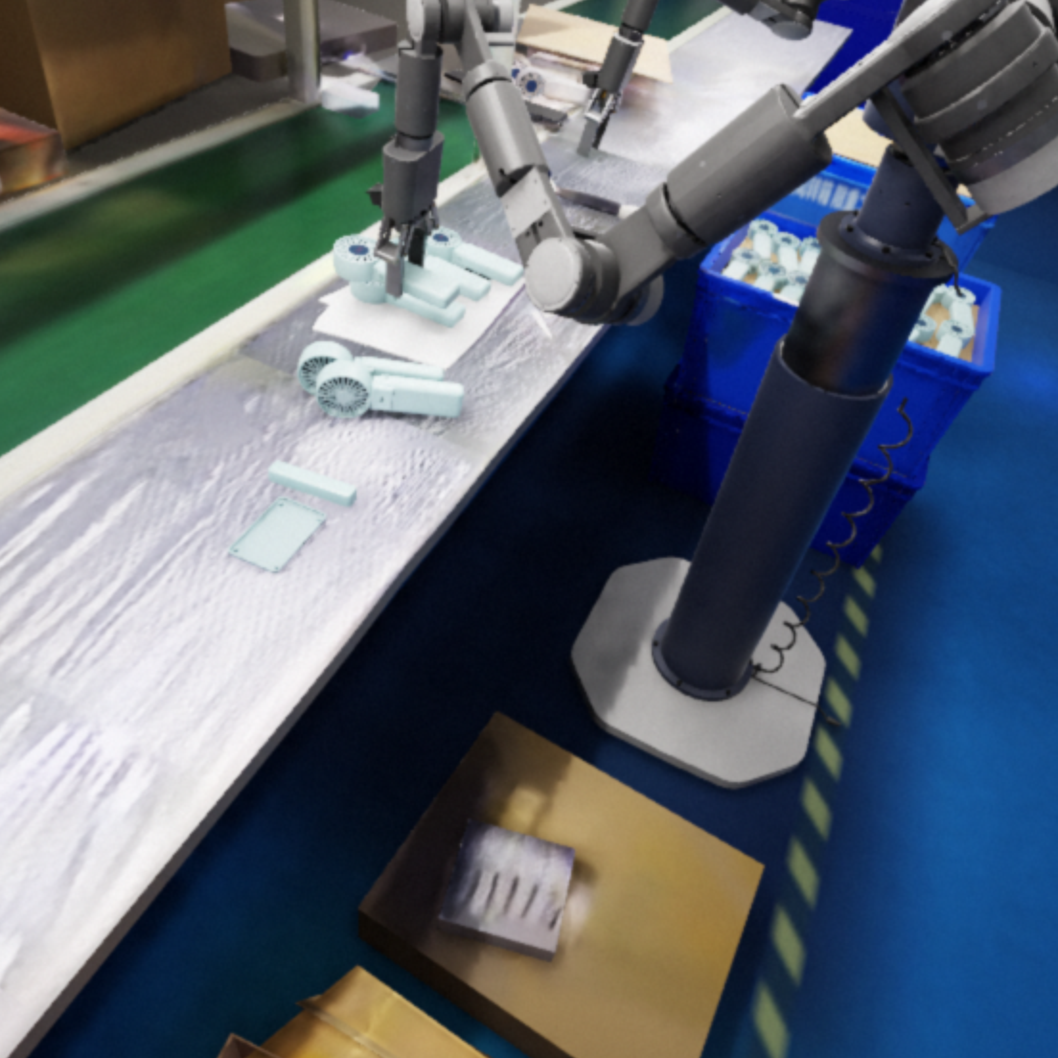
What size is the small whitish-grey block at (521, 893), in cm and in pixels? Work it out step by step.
Real span ≈ 17.1 cm
Edge pixels: (452, 874), (564, 906)
Span in pixels = √((564 - 452)² + (906 - 874)²) = 116 px
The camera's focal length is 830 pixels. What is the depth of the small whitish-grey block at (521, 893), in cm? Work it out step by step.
Depth = focal length · real span / span in pixels = 830 · 17.1 / 116 = 122.4 cm
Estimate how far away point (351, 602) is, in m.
0.824
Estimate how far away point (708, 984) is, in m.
1.204
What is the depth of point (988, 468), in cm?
244.5
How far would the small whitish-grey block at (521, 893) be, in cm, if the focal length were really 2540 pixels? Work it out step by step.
Depth = focal length · real span / span in pixels = 2540 · 17.1 / 116 = 374.4 cm
